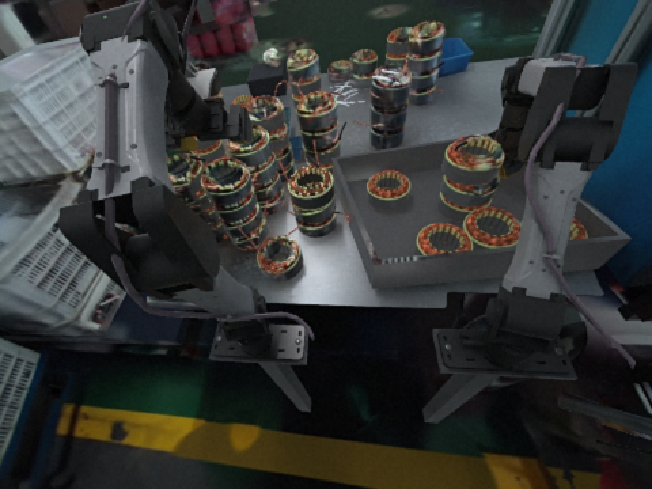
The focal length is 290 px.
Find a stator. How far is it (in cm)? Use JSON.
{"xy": [269, 120], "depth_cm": 79.4}
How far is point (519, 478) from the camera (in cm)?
94.3
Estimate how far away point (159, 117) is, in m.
0.308
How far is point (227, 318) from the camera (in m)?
0.451
